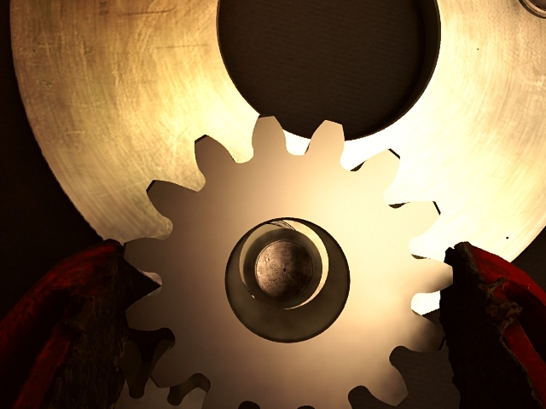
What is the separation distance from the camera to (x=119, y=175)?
0.122 metres

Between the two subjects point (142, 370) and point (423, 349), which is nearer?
point (423, 349)

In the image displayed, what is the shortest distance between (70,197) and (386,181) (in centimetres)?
7.5

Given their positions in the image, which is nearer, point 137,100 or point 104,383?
point 104,383

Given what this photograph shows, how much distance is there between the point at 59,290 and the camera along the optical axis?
68 millimetres

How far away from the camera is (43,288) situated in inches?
2.68

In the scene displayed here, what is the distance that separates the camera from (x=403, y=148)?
0.131m

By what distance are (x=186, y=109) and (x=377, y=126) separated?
0.046 metres

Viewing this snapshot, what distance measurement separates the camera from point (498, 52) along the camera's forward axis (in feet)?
0.441

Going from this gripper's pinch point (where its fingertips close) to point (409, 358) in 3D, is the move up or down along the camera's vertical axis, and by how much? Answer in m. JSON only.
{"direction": "down", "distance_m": 0.026}

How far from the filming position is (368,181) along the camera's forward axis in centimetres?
7.2

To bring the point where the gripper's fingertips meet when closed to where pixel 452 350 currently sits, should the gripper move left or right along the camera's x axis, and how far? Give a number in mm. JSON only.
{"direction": "right", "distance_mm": 21}

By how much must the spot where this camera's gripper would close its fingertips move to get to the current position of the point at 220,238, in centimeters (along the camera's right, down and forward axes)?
(-0.8, -0.7, -1.3)

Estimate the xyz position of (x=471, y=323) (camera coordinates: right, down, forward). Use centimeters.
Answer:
(2.4, 1.4, 6.9)

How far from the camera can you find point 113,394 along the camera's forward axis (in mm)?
68

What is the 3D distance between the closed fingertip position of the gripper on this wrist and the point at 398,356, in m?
0.066

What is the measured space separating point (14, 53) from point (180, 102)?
35 millimetres

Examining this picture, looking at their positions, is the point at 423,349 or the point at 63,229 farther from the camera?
the point at 63,229

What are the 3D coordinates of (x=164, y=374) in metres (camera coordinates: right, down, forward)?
(-0.014, 0.021, 0.072)

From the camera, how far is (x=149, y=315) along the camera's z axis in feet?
0.236

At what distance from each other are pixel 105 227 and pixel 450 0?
0.093 m

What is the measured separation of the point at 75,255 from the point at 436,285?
0.047 m

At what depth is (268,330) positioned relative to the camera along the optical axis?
7.6 centimetres

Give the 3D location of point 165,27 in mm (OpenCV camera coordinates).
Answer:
(-23, -38, 124)

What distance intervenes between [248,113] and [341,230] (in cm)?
6.0
